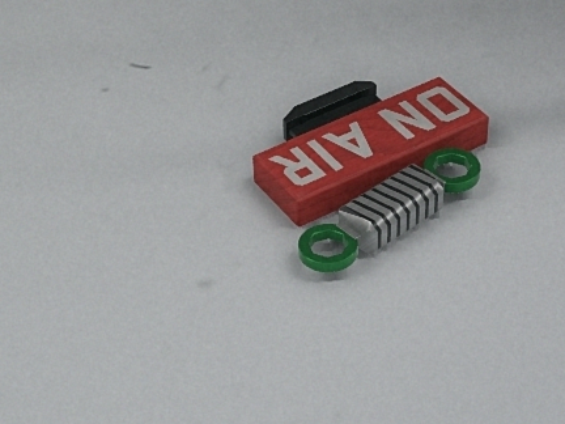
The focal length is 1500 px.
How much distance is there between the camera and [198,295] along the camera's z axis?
0.45 meters

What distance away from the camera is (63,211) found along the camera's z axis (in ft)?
1.58

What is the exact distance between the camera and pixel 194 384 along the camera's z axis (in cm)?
42.3

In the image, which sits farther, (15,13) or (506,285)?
(15,13)

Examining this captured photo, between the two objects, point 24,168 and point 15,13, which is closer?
point 24,168

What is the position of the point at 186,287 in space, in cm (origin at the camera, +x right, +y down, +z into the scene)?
(-2.9, 2.3, 45.3)

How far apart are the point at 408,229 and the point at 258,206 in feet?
0.16

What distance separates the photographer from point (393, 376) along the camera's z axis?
423 mm

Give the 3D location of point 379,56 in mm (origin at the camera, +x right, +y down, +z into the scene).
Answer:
(34, -55, 537)

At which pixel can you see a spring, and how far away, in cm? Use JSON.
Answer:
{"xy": [365, 216], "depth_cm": 45.4}

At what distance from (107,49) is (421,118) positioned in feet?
0.42

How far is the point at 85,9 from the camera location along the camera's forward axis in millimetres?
568

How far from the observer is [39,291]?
454 millimetres

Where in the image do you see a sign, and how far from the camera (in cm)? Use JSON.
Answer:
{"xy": [378, 143], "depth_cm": 48.1}

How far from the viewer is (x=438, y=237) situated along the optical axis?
0.47m

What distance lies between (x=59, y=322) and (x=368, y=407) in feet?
0.32

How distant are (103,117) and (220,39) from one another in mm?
58

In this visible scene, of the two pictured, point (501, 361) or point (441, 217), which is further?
point (441, 217)

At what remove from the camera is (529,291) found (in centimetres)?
44.6
